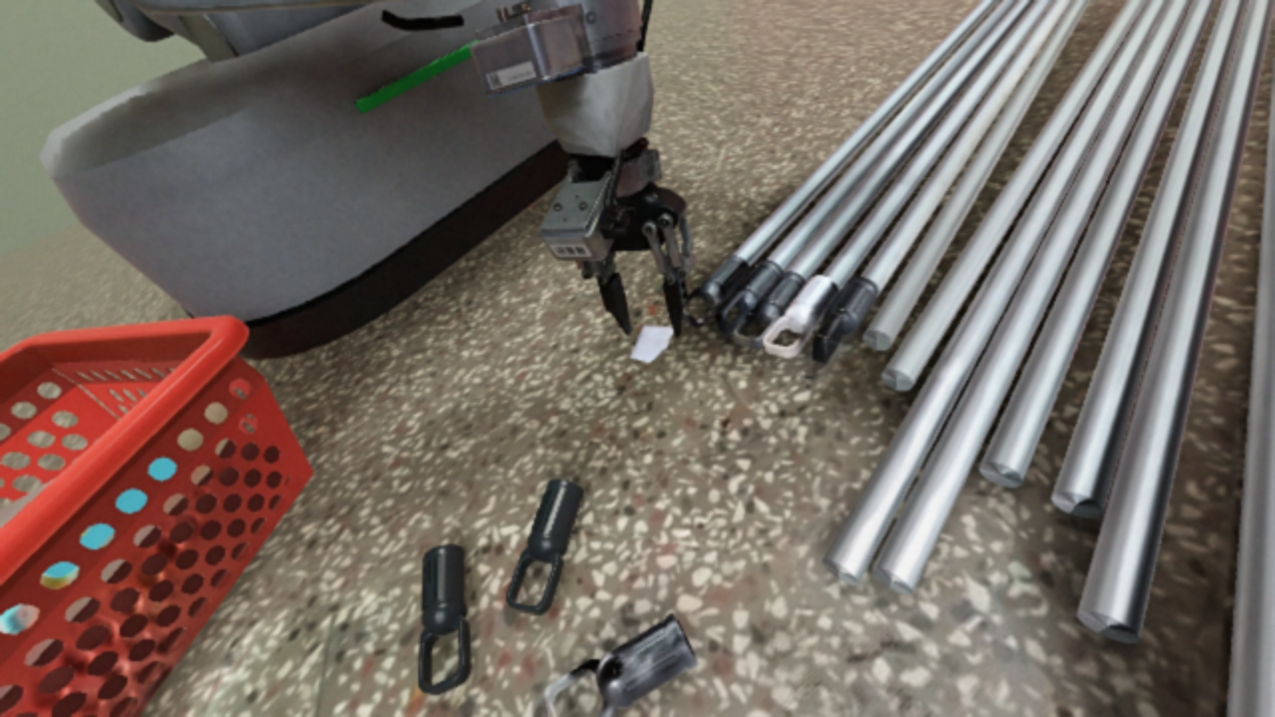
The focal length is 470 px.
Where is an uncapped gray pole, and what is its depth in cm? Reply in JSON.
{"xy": [1106, 413], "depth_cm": 27.2}
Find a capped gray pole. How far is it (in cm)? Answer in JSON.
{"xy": [771, 309], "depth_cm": 39.5}
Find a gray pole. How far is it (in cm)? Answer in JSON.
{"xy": [909, 361], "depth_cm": 33.0}
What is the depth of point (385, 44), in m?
0.421
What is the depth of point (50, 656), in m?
0.301
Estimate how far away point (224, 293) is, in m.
0.423
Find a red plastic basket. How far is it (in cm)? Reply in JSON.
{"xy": [42, 520], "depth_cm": 24.6}
